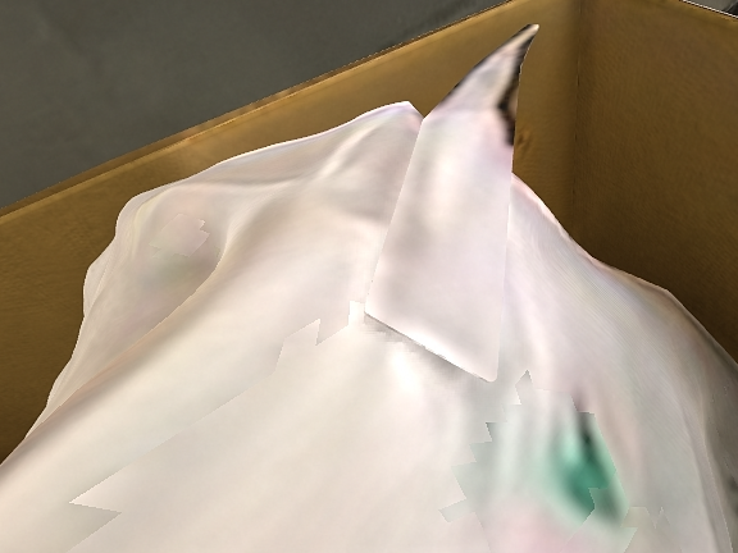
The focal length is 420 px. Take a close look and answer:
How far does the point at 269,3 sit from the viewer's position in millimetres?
279

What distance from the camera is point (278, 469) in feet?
0.090

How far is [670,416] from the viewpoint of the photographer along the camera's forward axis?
0.069 meters

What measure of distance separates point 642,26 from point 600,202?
0.258ft

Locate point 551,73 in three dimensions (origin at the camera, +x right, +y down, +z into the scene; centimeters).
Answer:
(7.2, -7.9, 16.0)

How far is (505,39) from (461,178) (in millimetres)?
122

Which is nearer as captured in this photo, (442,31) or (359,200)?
(359,200)

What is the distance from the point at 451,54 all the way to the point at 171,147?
0.101 meters

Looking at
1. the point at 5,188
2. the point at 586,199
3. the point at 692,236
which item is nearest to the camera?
the point at 692,236

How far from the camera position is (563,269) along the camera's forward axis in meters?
0.082

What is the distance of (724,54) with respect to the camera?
9.9cm

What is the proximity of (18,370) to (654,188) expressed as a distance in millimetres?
269

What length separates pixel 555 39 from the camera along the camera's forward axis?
0.151 meters

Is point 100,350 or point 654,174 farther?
point 654,174

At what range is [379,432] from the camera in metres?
0.034

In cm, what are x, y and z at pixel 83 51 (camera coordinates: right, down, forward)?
(-15.6, -12.4, 24.8)

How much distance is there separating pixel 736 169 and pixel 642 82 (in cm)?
4.2

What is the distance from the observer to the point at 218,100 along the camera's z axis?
0.293m

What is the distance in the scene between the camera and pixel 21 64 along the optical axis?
0.782 feet

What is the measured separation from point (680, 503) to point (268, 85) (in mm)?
320

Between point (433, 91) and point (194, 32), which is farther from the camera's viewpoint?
point (194, 32)

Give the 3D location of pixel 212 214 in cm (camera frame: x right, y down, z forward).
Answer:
(-2.7, -1.1, 7.7)

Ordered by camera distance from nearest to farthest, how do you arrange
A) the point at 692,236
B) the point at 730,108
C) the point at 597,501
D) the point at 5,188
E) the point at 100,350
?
the point at 597,501 → the point at 100,350 → the point at 730,108 → the point at 692,236 → the point at 5,188
